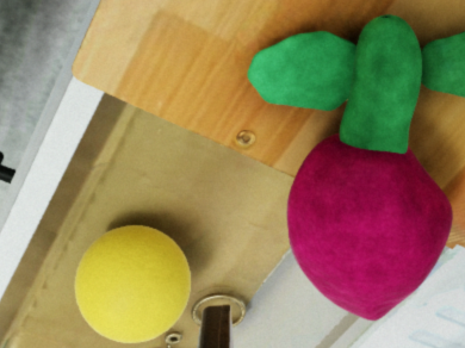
Prompt: lateral offset of the yellow ball from the gripper fingers? Measure in inches.
Response: 3.5 inches to the left

Prompt: how far ahead of the gripper tips is the purple toy vegetable @ (340, 206) along its axis
Measure in inches.
Response: roughly 1.8 inches

Prompt: Please report the distance between the fingertips and pixel (298, 173). Measure in inches.
Response: roughly 2.7 inches

Prompt: How far left or right of the fingertips is pixel (95, 137)? Measure in inches.
Response: 4.2 inches to the left

